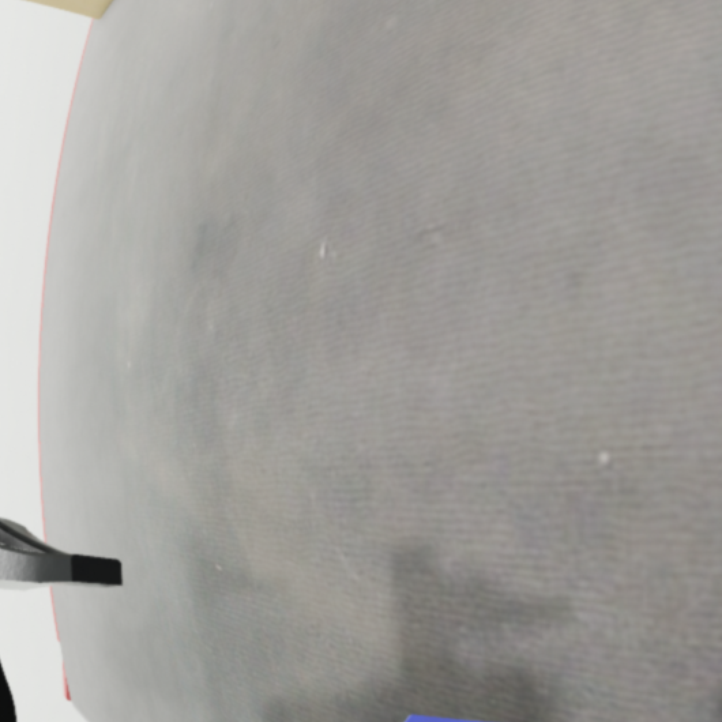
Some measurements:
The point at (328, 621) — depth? Maybe 30.8 cm.
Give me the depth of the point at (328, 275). 32.4 cm.
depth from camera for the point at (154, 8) Approximately 65.6 cm.
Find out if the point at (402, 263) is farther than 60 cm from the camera Nope.
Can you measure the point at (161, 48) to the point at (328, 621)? Estimated: 57.9 cm.
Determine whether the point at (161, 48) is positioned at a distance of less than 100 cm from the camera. Yep.
